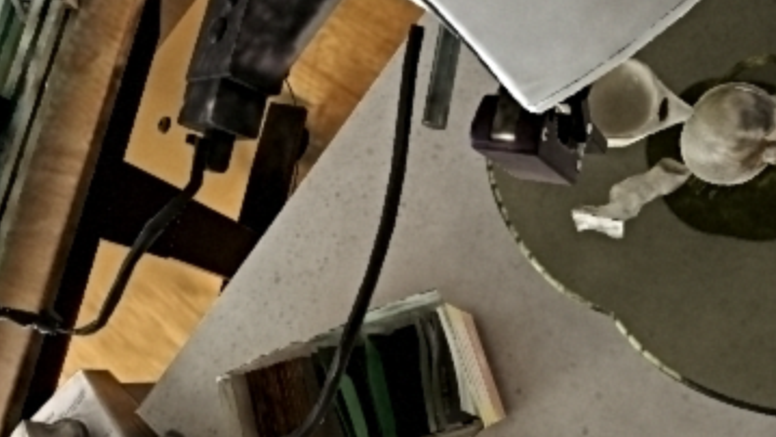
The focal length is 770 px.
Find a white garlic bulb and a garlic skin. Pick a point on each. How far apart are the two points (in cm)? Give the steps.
White garlic bulb: at (727, 133), depth: about 36.8 cm
Garlic skin: at (630, 206), depth: about 41.6 cm
Gap in the image plane: about 5.0 cm
Depth gap = 41.6 - 36.8 = 4.8 cm
Distance = sqrt(gap in the image plane^2 + depth gap^2) = sqrt(5.0^2 + 4.8^2) = 6.9 cm
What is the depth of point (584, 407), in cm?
49.8
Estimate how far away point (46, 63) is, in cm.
88.9
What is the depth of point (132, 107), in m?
0.953
